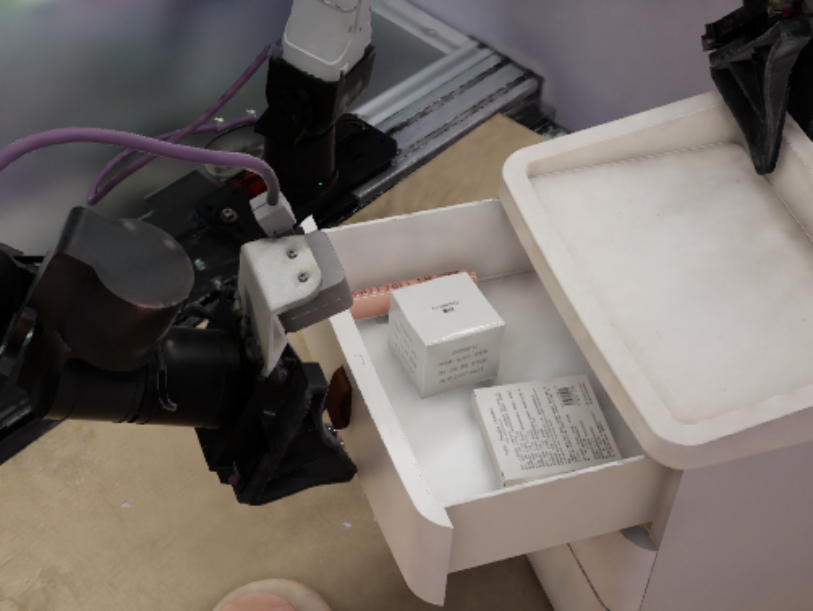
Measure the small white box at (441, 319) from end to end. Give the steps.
Physical size ~ 7.3 cm
Endpoints: (429, 280), (463, 387)
Size in the image = sqrt((463 - 429)**2 + (387 - 280)**2) = 112 px
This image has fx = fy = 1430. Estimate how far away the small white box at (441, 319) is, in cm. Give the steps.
Depth = focal length * physical size / size in the image = 1430 * 7.3 / 112 = 93.2 cm
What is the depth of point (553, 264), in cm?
89.0
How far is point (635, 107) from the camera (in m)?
1.369
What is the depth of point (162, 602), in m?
1.011
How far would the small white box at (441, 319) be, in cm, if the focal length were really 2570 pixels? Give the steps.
Depth = focal length * physical size / size in the image = 2570 * 7.3 / 112 = 167.5 cm
